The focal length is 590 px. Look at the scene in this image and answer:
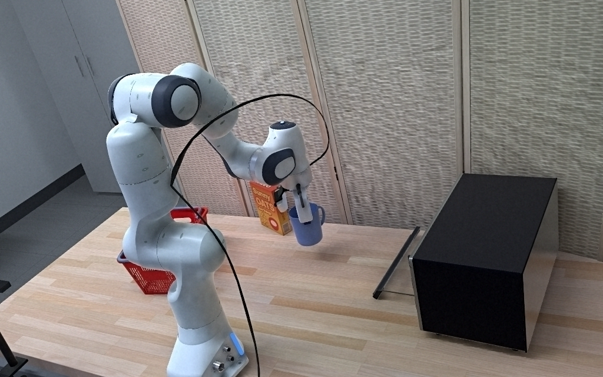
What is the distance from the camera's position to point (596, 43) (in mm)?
1265

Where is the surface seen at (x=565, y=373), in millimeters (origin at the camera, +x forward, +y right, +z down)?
(1223, 545, 381)

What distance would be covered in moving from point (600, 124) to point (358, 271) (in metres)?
0.724

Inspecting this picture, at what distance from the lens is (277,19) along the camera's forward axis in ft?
5.496

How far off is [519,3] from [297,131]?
599 mm

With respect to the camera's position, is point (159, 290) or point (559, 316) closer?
point (559, 316)

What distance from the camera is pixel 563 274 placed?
148.5 centimetres

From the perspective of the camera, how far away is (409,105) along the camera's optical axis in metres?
1.631

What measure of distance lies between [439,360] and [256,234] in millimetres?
831

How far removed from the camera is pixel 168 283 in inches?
68.99

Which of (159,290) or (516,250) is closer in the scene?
(516,250)

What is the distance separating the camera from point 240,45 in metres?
1.768

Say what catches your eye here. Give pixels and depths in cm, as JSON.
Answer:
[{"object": "toaster oven", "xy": [500, 281], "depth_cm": 120.4}]

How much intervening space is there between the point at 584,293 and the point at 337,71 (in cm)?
85.6

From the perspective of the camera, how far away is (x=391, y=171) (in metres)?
1.768

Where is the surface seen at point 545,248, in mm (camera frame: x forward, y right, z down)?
(1374, 566, 140)

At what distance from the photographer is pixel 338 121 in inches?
69.43

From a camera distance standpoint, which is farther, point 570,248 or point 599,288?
point 570,248
